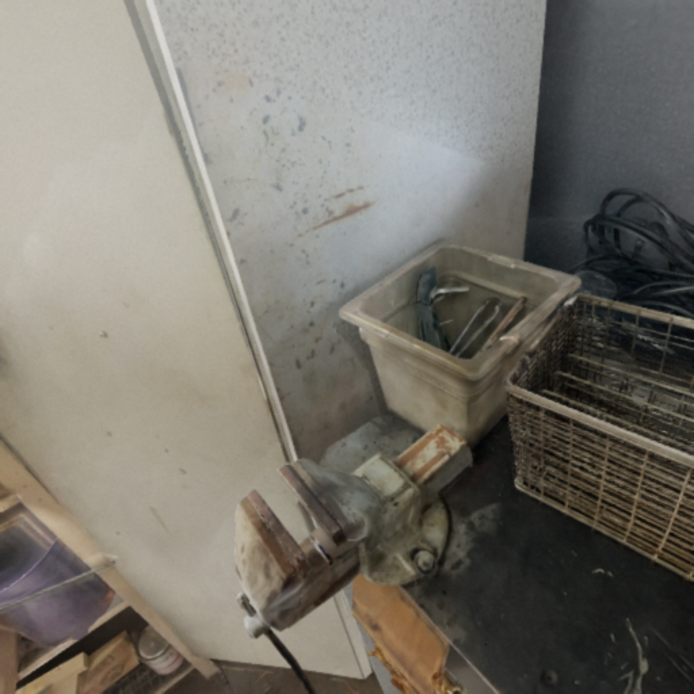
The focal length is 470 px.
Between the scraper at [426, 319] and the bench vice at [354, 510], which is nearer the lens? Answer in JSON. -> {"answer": "bench vice"}
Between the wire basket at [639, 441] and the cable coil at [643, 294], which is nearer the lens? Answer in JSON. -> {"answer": "wire basket"}
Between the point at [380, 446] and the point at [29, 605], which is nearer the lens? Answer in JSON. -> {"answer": "point at [380, 446]"}
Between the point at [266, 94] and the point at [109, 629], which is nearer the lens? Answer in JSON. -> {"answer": "point at [266, 94]"}
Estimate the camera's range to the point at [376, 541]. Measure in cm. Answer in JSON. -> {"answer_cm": 41}
